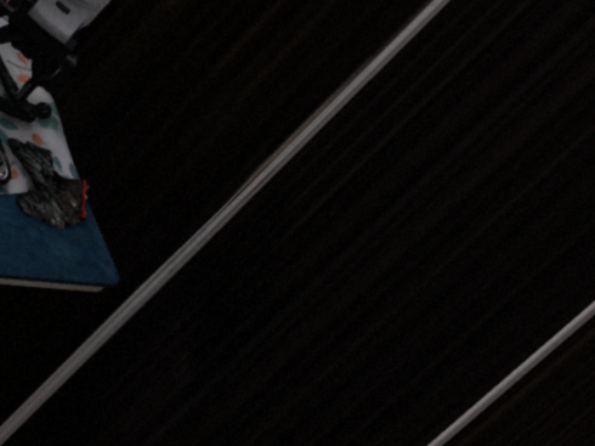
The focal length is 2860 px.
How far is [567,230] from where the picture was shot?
12.144 feet

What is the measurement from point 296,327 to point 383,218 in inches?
8.58

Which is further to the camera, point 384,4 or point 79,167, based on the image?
point 79,167

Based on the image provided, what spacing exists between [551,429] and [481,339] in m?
0.525

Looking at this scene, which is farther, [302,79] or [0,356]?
[0,356]

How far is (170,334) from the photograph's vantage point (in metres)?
4.477

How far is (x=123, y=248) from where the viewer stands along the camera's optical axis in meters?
4.609

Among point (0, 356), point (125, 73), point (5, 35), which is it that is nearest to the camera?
point (5, 35)

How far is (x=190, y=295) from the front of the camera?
176.10 inches

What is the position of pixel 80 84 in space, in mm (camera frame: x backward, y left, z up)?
(-4562, 344, 220)

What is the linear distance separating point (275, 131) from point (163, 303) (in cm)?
35.0

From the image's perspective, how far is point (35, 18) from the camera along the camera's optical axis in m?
3.754

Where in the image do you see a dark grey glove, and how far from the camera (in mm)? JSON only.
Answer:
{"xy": [57, 190], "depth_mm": 4234}

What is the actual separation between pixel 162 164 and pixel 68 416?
45.7 cm

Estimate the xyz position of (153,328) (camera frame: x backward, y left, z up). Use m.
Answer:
(-4.530, 0.228, -0.167)

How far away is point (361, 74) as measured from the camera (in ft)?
14.025

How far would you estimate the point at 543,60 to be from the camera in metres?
3.897

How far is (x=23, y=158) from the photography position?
4245mm
